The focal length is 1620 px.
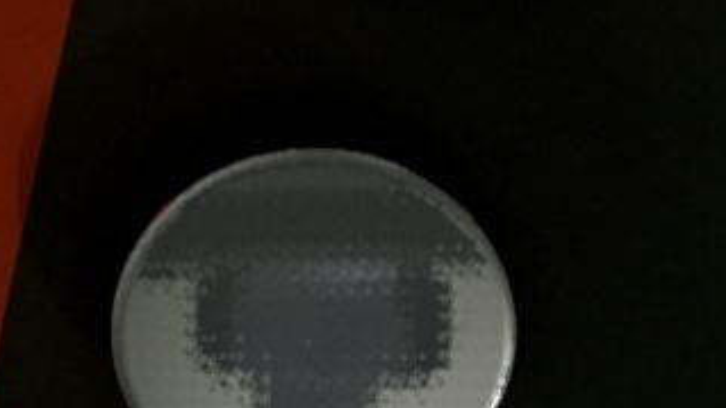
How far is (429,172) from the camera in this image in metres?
0.25

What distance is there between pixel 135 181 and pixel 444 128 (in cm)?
5.0

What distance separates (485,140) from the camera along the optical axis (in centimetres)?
25.8

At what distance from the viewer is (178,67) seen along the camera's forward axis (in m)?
0.25

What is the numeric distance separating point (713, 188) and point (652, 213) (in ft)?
0.03

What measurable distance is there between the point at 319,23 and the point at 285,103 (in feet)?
0.05

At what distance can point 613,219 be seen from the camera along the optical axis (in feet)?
0.86

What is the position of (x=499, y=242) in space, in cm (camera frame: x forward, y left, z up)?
(26.4, -2.2, -0.6)

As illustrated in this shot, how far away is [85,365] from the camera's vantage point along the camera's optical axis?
270 millimetres

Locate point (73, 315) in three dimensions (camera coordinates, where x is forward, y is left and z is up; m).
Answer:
(0.267, 0.048, -0.018)

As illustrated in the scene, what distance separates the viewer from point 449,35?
25.1 centimetres

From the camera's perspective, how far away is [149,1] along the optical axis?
248 mm

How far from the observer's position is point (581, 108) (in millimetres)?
256

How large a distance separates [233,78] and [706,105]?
0.07 meters

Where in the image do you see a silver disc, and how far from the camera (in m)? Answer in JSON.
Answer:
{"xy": [378, 274], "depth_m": 0.248}
